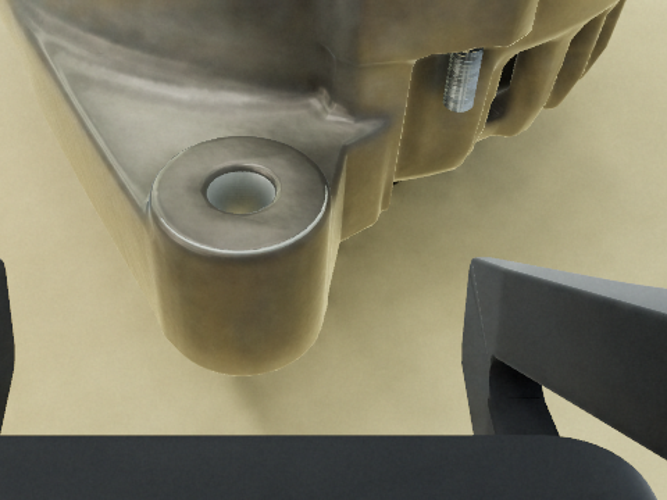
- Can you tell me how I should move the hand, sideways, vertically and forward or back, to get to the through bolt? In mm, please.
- 33 millimeters right, 16 millimeters up and 42 millimeters forward in the hand's frame.
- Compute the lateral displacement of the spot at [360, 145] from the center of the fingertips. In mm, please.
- About 18 millimeters right.
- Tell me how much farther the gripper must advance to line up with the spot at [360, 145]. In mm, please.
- The spot at [360, 145]: 37 millimeters.
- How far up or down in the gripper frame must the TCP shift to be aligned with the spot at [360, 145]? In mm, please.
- Moving 8 millimeters up aligns it.
